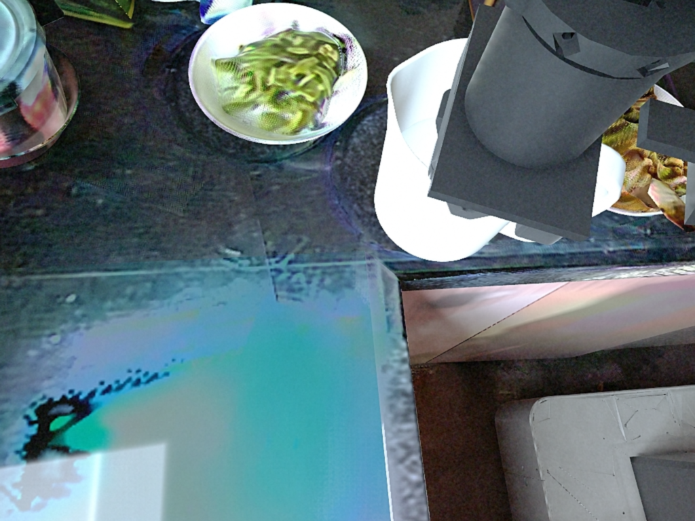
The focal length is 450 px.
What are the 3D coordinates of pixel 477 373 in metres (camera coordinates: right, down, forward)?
(0.337, 0.293, 1.156)

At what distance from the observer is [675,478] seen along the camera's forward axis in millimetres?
771

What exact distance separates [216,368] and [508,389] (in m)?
0.967

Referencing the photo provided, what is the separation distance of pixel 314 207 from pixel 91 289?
0.687 ft

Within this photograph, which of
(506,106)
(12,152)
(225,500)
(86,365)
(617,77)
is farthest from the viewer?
(12,152)

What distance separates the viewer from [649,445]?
35.13 inches

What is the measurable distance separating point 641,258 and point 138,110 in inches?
20.42

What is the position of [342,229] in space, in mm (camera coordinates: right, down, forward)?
(-5, -29, 422)

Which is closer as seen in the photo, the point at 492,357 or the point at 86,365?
the point at 86,365

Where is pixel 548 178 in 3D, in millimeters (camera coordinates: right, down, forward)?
(82, -33, 182)

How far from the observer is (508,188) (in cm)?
18.0

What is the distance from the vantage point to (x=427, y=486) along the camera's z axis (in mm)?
1057

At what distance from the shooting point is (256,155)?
444 millimetres

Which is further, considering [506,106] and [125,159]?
[125,159]

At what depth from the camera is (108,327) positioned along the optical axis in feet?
1.236

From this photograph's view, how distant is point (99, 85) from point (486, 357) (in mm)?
978

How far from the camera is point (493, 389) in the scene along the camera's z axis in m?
1.145

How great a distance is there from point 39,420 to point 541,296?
530 millimetres

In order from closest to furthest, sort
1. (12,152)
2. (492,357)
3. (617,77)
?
(617,77), (12,152), (492,357)

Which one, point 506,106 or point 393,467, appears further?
point 393,467

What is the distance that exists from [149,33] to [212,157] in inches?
6.89

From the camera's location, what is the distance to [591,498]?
2.781ft

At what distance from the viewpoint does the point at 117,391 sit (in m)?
0.360
